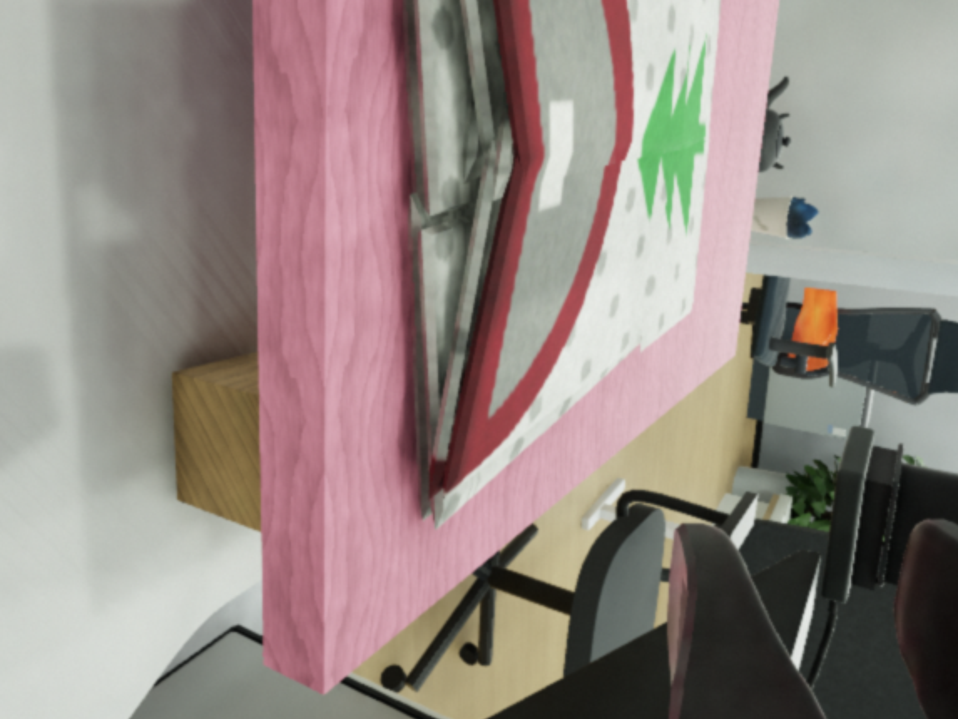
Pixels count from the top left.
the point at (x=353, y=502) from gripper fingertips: 0.102 m
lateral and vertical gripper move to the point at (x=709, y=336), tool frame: right 0.074 m, down 0.085 m
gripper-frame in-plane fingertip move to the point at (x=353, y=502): left 0.082 m, down 0.024 m
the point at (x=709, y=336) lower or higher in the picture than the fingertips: higher
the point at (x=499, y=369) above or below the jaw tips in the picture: above
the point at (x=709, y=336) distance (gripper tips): 0.360 m
